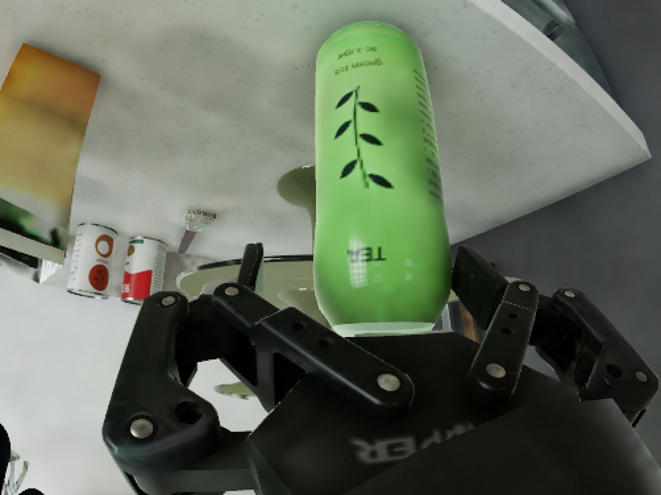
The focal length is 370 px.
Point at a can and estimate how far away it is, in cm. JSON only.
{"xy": [94, 242], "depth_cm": 52.9}
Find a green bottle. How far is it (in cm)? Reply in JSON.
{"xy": [407, 236], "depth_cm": 14.5}
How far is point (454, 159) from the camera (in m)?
0.34
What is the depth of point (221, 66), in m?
0.23
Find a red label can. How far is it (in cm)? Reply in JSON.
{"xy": [137, 279], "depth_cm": 56.9}
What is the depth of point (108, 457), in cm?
52.7
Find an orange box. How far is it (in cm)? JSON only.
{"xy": [30, 133], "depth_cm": 18.4}
